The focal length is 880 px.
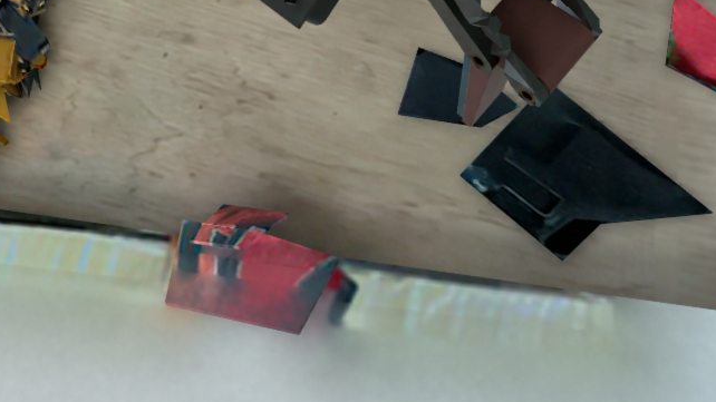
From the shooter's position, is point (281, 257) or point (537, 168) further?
point (537, 168)

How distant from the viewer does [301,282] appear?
1.288 feet

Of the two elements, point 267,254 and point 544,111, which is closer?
point 267,254

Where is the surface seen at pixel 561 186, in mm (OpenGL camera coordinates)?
(104, 7, -450)

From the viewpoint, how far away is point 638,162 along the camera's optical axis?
1.479ft

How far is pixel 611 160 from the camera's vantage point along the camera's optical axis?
0.452 metres

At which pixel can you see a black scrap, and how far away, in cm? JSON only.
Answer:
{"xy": [570, 176], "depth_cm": 45.1}

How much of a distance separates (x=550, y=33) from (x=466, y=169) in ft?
0.637

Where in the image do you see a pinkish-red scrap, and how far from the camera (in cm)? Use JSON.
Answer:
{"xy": [698, 32], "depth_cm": 47.0}

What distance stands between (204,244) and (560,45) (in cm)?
19.8

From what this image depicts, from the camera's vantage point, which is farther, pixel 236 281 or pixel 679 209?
pixel 679 209

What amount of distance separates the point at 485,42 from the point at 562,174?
203 mm

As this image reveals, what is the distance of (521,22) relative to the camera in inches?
10.46

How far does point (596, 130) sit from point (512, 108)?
4.4 cm

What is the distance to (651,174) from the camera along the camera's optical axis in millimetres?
448

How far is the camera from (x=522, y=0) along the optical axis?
0.268 metres

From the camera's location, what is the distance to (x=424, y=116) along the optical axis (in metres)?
0.466

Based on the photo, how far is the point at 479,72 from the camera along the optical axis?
28.9 cm

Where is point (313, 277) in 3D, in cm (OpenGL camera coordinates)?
(-2.0, -3.5, -39.3)
